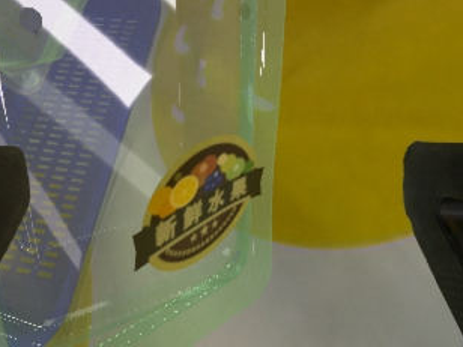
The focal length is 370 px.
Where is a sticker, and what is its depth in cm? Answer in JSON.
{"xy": [181, 208], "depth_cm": 12.4}
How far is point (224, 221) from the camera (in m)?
0.144
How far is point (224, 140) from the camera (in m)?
0.131
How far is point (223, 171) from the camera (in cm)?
13.6
